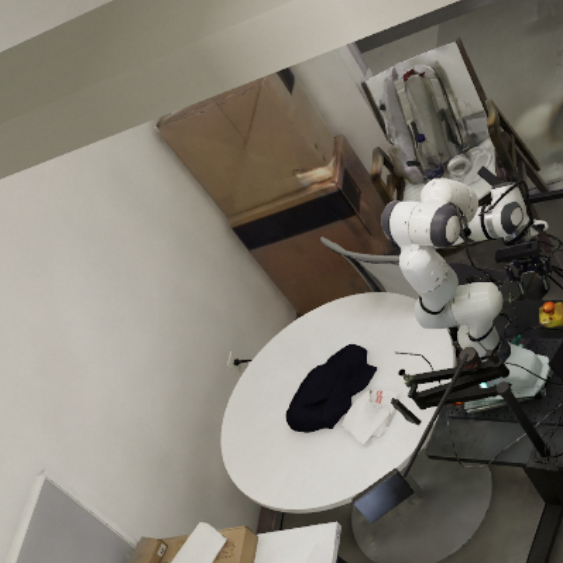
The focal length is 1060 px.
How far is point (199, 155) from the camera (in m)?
4.33
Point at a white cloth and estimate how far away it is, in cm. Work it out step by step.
Location: (376, 411)
Opposite edges: (355, 401), (390, 424)
Apparent size = √((390 − 355)² + (424 − 401)²) = 42 px
Actual size ≈ 14.4 cm
Distance = focal length × actual size / apparent size = 1060 × 14.4 / 42 = 363.4 cm
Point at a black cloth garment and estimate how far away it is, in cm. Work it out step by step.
Location: (346, 368)
Opposite edges: (297, 431), (362, 347)
Apparent size = √((362 − 297)² + (431 − 347)²) = 106 px
Actual size ≈ 37.2 cm
Distance = focal length × actual size / apparent size = 1060 × 37.2 / 106 = 372.0 cm
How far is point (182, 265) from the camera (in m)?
4.26
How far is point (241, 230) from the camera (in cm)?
459.0
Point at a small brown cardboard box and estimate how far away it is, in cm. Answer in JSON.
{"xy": [148, 560], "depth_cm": 342.5}
